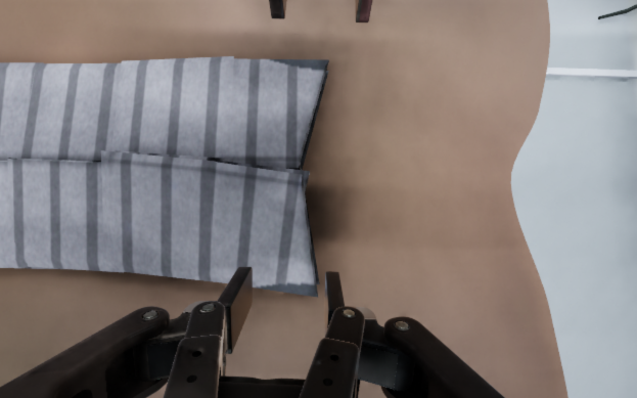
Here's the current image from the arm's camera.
Input: How far does the point at (x=359, y=280) lie from the point of view of this shot, in cm?
Output: 22.0
Input: Tell me how far into the scene the point at (x=572, y=84) sits, measured from the camera. Use cm.
Output: 100.0
Input: how far between the point at (x=510, y=149) and the point at (x=96, y=179)
Use cm.
Output: 29.0
Input: I want to know how far the point at (x=565, y=44) is from the camera. Use cm.
Output: 101.3
Input: Estimate the camera's range to the point at (x=137, y=80). Use cm.
Output: 21.6
Input: Work out how far the point at (x=136, y=223) is from the camera's viewpoint. Use cm.
Output: 20.1
Input: What's the depth of the point at (x=510, y=149) in this frame, in cm?
Output: 23.0
Input: What's the depth to the point at (x=96, y=179), in cm?
Output: 20.5
